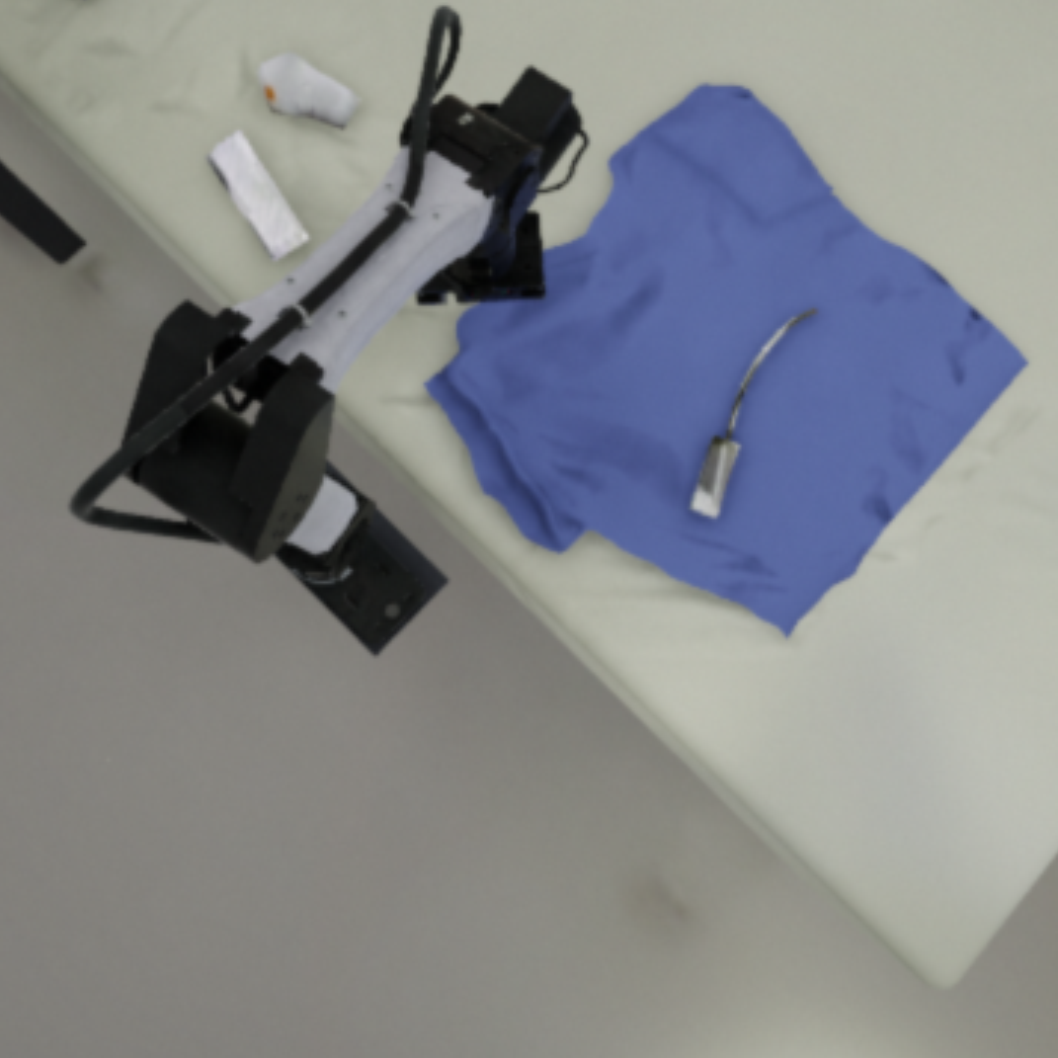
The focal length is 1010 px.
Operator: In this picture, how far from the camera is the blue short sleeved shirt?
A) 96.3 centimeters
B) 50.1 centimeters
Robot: A)
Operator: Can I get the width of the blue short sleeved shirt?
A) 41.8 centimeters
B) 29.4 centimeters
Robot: A)
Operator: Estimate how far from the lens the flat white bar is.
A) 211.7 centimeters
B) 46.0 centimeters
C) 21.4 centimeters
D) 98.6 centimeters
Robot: D)
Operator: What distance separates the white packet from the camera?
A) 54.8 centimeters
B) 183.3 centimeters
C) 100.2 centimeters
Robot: C)
